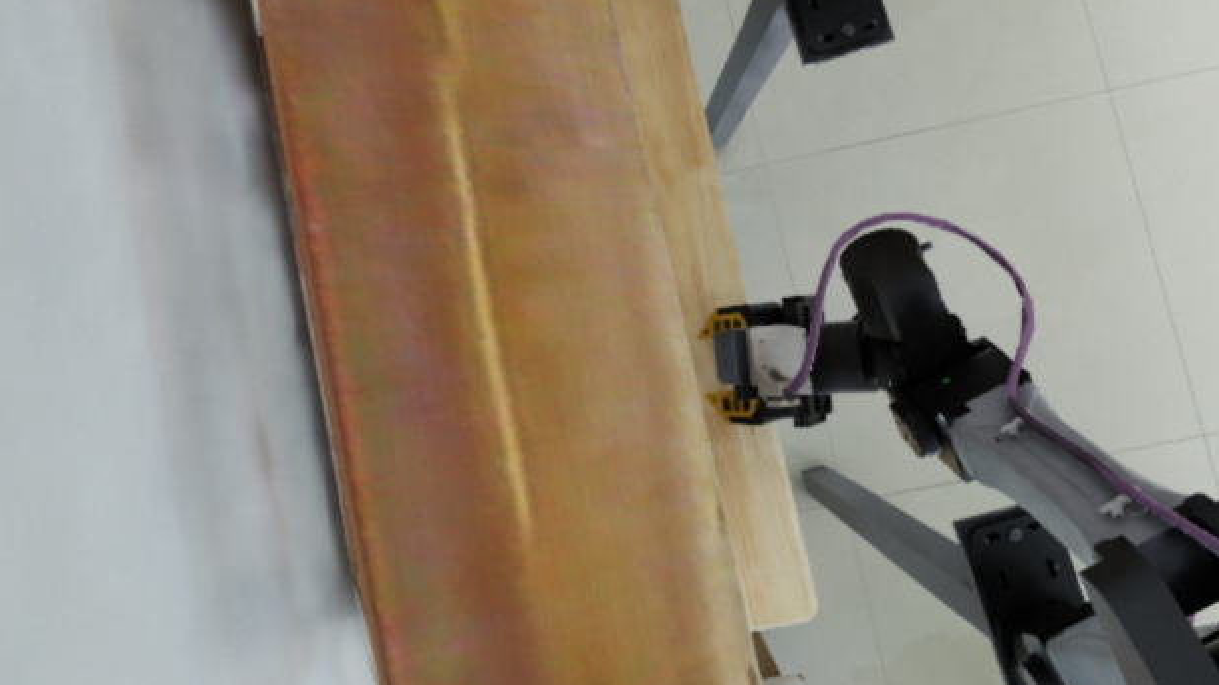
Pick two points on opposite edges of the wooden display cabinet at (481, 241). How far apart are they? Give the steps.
True span ≈ 19.9 cm
Edge pixels: (300, 281), (657, 203)
Span in pixels = √((657 - 300)² + (281 - 203)²) = 365 px
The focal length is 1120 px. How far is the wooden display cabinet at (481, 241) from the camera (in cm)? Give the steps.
Depth = focal length · true span / span in pixels = 1120 · 19.9 / 365 = 61.1 cm
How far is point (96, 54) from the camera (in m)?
0.686
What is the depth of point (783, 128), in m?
1.996
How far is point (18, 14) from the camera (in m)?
0.595
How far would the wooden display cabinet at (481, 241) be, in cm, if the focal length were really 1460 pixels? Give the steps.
Depth = focal length · true span / span in pixels = 1460 · 19.9 / 365 = 79.6 cm
